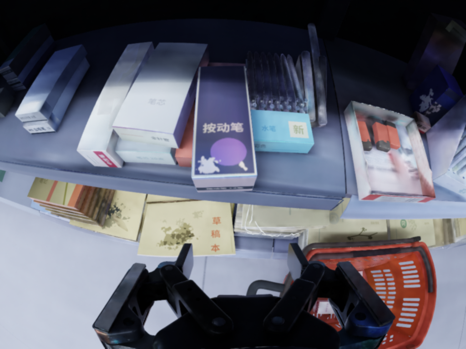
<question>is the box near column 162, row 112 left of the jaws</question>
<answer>Yes.</answer>
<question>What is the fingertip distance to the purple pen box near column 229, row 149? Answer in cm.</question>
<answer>Approximately 8.5 cm.</answer>
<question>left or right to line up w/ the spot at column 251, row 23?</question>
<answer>Right.</answer>
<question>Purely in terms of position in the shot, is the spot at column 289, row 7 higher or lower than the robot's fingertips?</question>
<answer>Higher.</answer>
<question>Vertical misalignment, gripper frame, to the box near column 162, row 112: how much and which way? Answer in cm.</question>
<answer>11.9 cm up.</answer>
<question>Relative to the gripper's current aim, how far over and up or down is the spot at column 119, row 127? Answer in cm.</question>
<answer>11.8 cm left, 10.7 cm up.</answer>
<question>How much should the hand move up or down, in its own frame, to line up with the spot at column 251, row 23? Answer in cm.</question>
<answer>33.3 cm up.</answer>
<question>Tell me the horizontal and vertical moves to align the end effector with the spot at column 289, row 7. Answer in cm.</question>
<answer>10.3 cm right, 35.9 cm up.</answer>
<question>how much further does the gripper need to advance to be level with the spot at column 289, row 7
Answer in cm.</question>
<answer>Approximately 20.4 cm.</answer>
